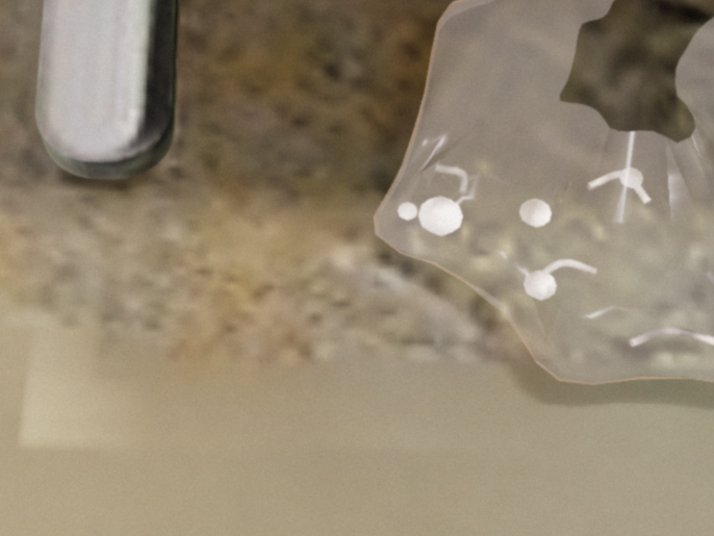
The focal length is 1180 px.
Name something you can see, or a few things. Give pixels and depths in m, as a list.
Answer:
- clear plastic bag (484,207): 0.597 m

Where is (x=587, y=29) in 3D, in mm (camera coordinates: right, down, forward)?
(133, -137, 698)

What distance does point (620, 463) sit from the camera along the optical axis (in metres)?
0.59

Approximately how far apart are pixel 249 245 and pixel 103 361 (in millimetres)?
99

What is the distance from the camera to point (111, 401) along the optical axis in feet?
1.94

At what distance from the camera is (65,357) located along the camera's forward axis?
601 millimetres

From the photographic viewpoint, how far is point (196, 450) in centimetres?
58.4

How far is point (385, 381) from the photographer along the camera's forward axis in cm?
60.4

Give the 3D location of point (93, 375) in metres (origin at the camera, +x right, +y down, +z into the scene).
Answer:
(-0.134, 0.055, 0.597)

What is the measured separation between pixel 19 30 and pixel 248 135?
0.482 feet

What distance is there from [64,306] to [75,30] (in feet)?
0.49

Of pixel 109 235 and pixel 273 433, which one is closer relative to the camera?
pixel 273 433

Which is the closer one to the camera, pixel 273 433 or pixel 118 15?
pixel 273 433

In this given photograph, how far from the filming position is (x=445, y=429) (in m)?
0.59

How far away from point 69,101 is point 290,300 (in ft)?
0.51

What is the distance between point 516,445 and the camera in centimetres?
59.3

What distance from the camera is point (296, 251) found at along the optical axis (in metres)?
0.63
